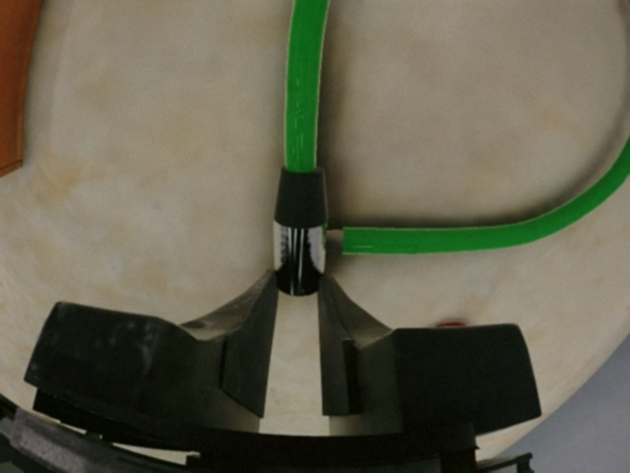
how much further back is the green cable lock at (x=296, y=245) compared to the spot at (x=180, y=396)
8.3 cm
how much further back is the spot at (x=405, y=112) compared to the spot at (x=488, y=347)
8.5 cm
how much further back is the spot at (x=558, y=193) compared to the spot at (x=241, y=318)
5.2 cm
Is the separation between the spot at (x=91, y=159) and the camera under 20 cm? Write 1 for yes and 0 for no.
1
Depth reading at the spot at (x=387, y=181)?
13.4 cm
